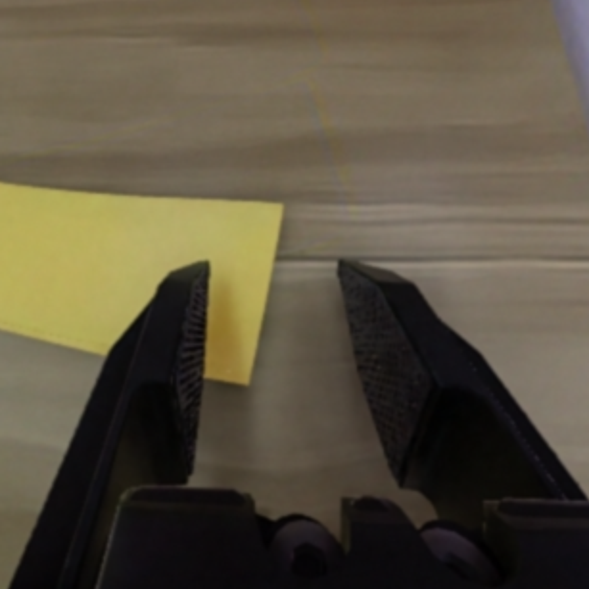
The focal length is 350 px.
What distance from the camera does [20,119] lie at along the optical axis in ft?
0.394

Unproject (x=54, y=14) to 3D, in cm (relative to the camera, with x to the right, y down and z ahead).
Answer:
(-11.2, -13.2, 12.8)

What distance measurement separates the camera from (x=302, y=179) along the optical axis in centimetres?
13.3

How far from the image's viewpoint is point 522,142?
0.480 feet

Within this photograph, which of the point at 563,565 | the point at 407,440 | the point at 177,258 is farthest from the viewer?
the point at 177,258

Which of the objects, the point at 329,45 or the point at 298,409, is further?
the point at 329,45

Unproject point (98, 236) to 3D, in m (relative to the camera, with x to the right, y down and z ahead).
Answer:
(-0.073, -0.022, 0.116)

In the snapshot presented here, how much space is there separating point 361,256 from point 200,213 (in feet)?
0.197

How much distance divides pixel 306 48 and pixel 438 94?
0.188 feet

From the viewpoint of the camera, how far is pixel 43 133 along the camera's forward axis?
0.397ft

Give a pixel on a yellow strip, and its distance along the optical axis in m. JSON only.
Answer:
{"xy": [93, 263], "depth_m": 0.115}

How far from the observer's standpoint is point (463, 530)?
3.0 cm

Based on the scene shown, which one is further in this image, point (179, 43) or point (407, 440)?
point (179, 43)

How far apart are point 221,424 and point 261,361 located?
0.93 inches

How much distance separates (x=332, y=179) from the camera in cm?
13.5

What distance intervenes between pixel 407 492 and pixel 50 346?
0.405ft

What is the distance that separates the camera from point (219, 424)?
118 mm

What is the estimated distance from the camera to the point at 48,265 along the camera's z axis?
11.3 centimetres
